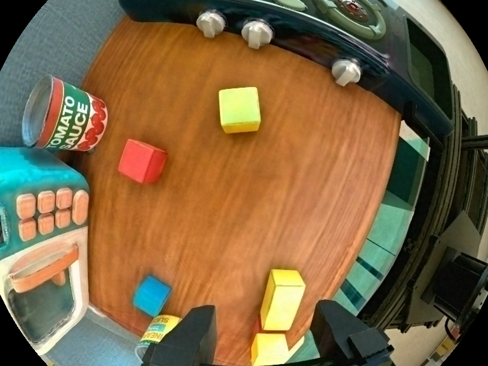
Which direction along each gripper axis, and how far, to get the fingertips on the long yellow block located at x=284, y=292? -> 2.4 centimetres to the right, 2.9 centimetres down, 5.3 centimetres forward
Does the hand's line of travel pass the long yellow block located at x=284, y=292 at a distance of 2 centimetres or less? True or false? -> False
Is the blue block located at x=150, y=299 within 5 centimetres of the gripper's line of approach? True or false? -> False
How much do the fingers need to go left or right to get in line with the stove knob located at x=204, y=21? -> 4.8 centimetres to the left
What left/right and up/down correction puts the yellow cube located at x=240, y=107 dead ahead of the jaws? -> 1.4 centimetres to the left, 12.1 centimetres up
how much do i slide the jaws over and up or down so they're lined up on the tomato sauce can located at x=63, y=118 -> 16.4 centimetres to the left, 12.2 centimetres up
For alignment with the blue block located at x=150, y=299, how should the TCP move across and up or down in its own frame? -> 10.2 centimetres to the left, 4.8 centimetres down
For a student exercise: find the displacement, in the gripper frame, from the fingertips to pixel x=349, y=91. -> 9.8 centimetres to the right, 15.8 centimetres up, 8.3 centimetres forward
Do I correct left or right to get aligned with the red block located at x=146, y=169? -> Left
